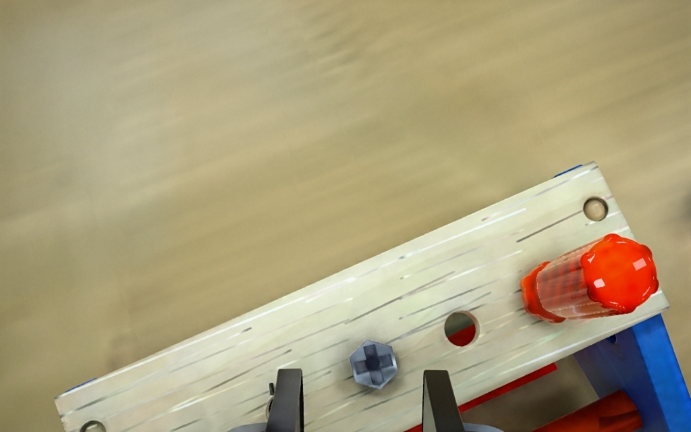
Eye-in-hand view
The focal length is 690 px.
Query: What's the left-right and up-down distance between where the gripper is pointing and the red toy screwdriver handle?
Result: 78 mm right, 35 mm up.
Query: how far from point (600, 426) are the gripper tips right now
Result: About 176 mm.
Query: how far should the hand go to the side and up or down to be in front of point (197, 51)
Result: 99 mm left, 102 mm up.
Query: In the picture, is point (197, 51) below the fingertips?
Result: No.
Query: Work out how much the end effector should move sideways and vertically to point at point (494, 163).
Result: 87 mm right, 35 mm up.
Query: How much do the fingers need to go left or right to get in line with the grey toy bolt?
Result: 7 mm right.
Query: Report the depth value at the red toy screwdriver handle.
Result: About 213 mm.
